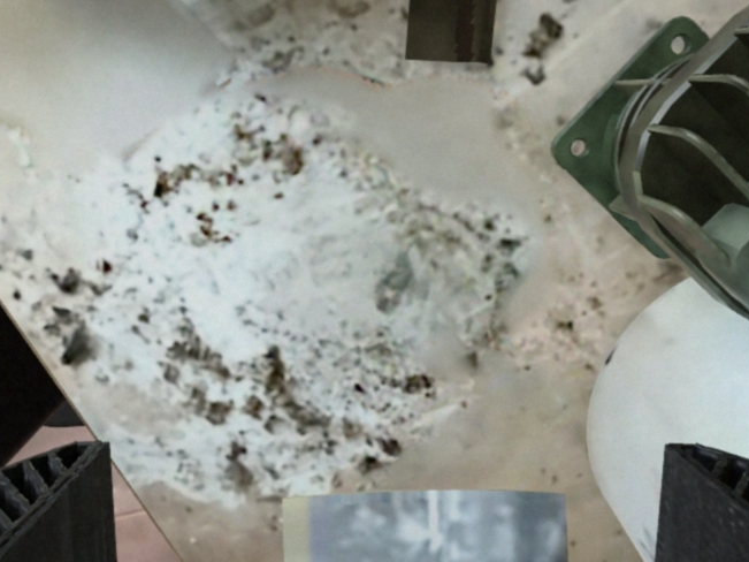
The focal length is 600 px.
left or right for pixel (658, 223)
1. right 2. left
1
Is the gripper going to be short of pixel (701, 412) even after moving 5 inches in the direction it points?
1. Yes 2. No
2
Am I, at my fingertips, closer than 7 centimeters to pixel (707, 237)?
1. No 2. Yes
1
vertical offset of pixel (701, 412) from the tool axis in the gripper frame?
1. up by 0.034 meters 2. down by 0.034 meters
2
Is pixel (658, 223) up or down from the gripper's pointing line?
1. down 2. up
2
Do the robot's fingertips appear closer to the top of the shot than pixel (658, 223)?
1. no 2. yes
1
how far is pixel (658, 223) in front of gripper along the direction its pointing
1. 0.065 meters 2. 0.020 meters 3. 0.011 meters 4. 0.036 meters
1
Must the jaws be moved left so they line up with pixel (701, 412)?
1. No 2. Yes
1
